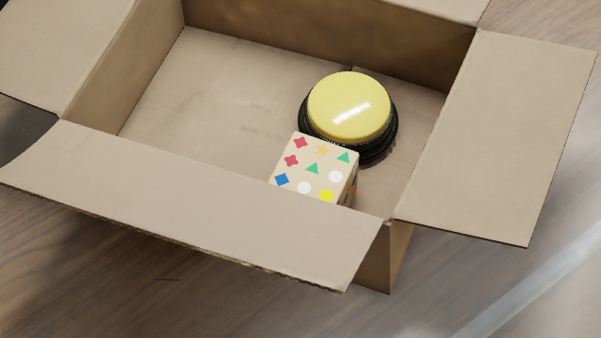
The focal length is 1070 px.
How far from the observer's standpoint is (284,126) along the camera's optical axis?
95.3 centimetres

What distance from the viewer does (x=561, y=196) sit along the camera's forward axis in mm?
910

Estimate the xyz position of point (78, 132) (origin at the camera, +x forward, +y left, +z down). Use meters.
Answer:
(0.834, 0.173, -0.028)

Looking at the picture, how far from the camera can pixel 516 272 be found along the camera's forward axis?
873mm

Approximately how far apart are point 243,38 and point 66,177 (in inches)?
11.32

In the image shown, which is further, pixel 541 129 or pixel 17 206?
pixel 17 206

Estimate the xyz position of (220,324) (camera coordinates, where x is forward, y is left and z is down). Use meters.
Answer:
(0.861, 0.064, 0.125)

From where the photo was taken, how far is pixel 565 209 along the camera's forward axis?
90.3 centimetres

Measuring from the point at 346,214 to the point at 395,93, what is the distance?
0.724 feet

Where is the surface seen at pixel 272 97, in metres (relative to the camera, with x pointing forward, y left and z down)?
(0.972, 0.025, -0.065)

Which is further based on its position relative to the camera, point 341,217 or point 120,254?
point 120,254

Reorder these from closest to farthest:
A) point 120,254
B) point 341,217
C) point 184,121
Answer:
point 341,217 < point 120,254 < point 184,121

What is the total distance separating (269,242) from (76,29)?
0.290m

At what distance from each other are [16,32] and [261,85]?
0.222m

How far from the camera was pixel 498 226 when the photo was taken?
2.501 ft

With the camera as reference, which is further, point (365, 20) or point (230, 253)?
point (365, 20)

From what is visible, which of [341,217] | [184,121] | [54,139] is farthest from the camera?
[184,121]

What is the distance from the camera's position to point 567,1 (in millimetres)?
1028

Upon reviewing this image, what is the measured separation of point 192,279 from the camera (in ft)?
2.901

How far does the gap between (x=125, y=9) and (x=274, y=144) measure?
173mm

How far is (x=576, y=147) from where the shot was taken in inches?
36.87

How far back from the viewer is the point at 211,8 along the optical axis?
0.998 m

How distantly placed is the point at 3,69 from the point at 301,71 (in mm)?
268
